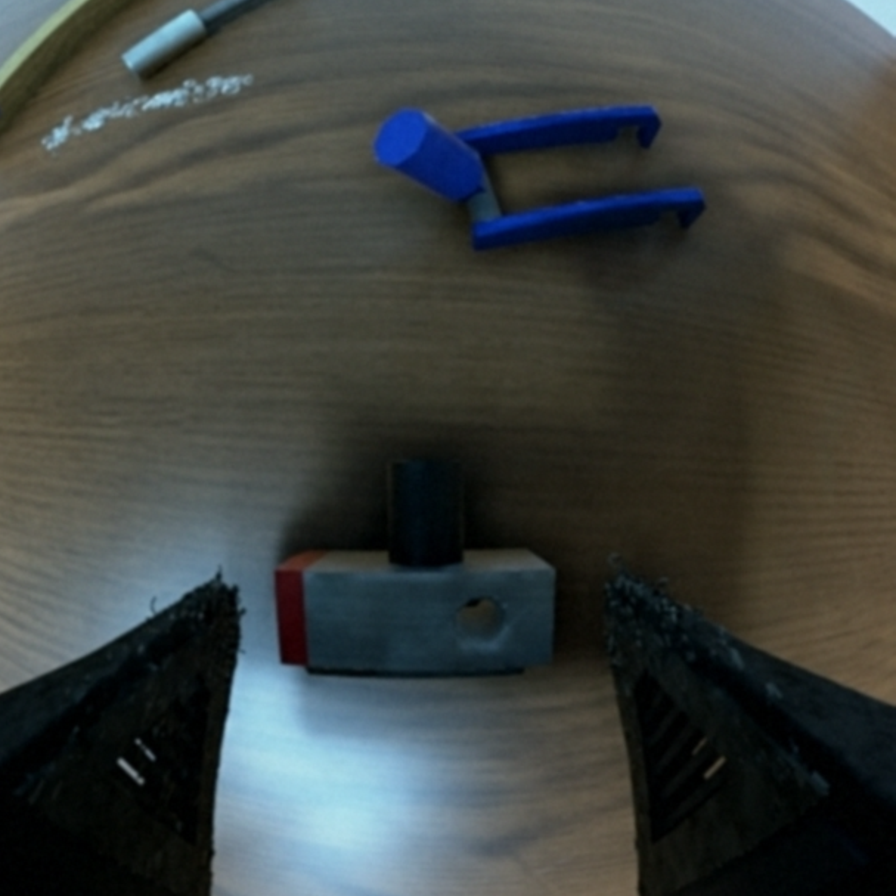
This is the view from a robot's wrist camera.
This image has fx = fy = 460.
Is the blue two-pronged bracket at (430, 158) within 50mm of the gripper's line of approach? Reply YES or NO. NO
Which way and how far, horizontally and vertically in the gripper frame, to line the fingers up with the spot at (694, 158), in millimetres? right: 86, up: 99
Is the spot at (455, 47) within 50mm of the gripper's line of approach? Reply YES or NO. NO
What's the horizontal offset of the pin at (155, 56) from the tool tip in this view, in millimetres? left: 98
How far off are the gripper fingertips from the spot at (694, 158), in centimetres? 15.0
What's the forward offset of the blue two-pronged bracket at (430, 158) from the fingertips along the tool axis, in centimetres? 3.4
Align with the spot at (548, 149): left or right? right
